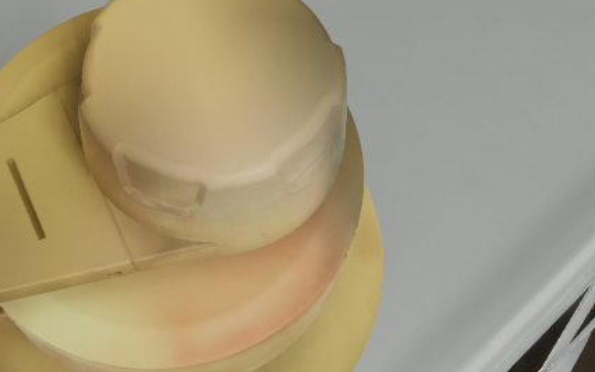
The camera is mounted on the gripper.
| camera-to-point (116, 268) distance | 131 mm. |
| measured distance point (142, 183) to point (151, 225) | 11 mm. |
| closer to camera (point (142, 183) vs point (255, 357)) | Point (142, 183). |
| depth of point (77, 318) | 133 mm. |
| point (151, 225) depth value | 132 mm. |
